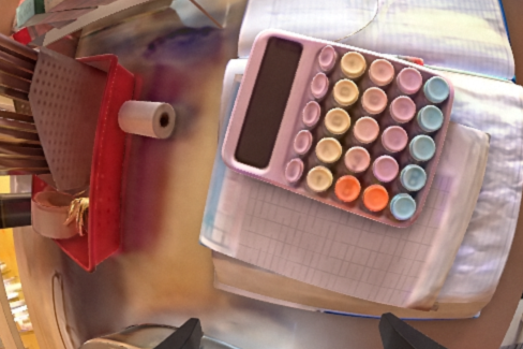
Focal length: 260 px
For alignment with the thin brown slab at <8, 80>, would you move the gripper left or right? For the thin brown slab at <8, 80>, it's left.
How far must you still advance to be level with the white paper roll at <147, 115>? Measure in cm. About 15.6 cm, forward only.
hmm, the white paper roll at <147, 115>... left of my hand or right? Hmm, left.
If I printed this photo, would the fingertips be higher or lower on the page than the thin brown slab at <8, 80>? The fingertips are lower in the photo.
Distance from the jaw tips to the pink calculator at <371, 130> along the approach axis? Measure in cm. Looks like 6.6 cm.
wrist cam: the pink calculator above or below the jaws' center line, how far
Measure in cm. Offset is 8.7 cm up.
